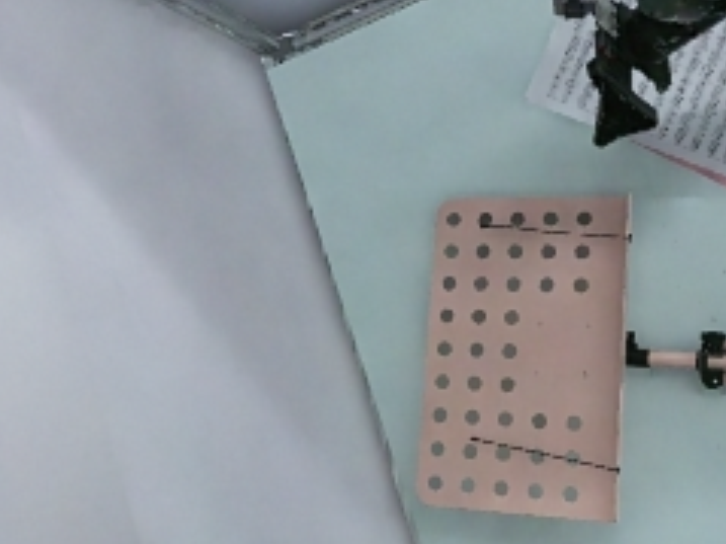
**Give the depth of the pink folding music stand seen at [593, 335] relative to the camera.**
About 160 cm.

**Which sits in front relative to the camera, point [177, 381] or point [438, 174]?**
Point [177, 381].

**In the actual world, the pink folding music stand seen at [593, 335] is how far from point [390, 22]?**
About 52 cm.

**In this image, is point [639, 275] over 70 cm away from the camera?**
Yes.

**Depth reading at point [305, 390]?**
About 157 cm.

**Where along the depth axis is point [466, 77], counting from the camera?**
About 172 cm.

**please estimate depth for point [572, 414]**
About 159 cm.

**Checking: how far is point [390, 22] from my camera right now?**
About 176 cm.

